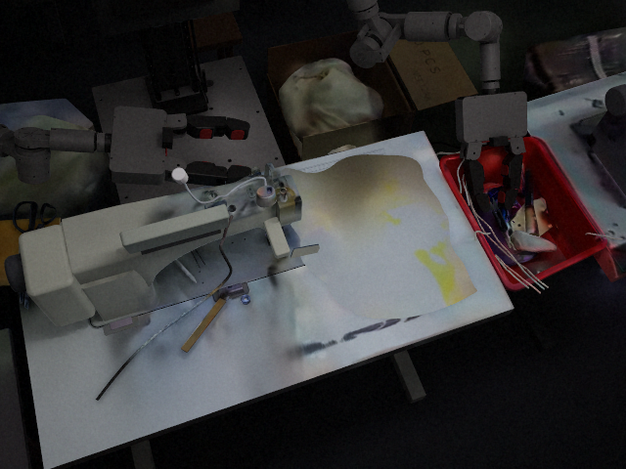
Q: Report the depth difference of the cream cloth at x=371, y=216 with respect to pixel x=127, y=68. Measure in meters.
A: about -1.2 m
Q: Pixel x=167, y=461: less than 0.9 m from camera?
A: nope
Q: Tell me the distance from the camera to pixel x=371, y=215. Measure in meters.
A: about 1.5 m
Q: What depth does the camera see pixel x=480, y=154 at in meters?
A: about 1.6 m
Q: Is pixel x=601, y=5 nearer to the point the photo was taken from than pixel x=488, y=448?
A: nope
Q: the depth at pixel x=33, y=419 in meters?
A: about 2.0 m
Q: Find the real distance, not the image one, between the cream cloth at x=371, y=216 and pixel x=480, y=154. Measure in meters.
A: about 0.4 m
